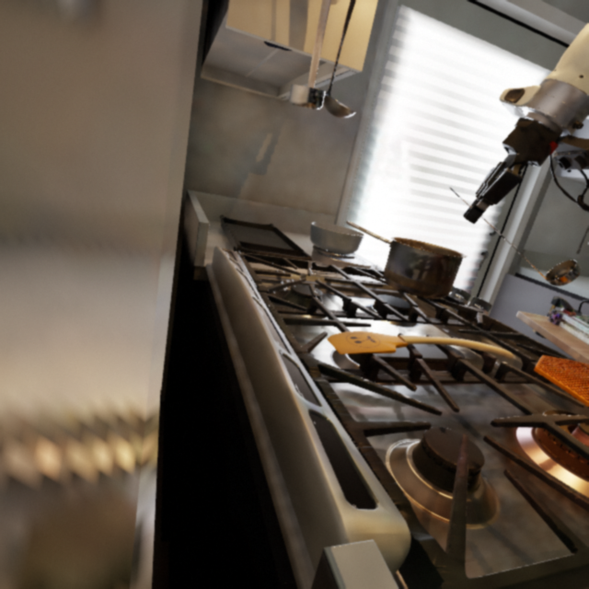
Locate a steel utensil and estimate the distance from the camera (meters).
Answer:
(571, 271), 0.634 meters

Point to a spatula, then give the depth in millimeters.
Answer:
(360, 339), 516 millimeters

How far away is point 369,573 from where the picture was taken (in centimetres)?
14.7

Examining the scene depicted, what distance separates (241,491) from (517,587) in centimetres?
26.1

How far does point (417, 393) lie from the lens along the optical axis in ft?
1.87

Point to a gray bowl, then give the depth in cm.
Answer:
[321, 239], 113.6 cm

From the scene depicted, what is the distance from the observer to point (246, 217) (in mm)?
1566

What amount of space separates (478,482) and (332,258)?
827mm

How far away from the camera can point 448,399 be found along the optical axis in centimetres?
41.7

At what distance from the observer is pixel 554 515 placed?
0.28 meters

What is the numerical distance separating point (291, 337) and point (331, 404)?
14.2cm

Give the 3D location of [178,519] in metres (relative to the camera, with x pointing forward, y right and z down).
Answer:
(0.963, -0.303, 0.586)

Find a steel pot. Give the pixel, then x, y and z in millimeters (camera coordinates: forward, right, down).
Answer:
(418, 273), at (804, 269, -45)

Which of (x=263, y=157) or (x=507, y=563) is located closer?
(x=507, y=563)

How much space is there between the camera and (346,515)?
22.1 centimetres

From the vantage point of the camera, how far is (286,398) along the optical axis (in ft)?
1.03

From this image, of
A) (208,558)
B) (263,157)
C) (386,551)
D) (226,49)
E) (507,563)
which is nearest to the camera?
(386,551)

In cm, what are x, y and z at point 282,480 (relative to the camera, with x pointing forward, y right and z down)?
(30.3, -0.9, 15.3)

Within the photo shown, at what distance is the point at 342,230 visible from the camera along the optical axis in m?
1.27

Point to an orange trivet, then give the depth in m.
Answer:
(572,372), 0.555 m

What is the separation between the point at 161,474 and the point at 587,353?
4.617ft

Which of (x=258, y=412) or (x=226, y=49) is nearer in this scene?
(x=258, y=412)
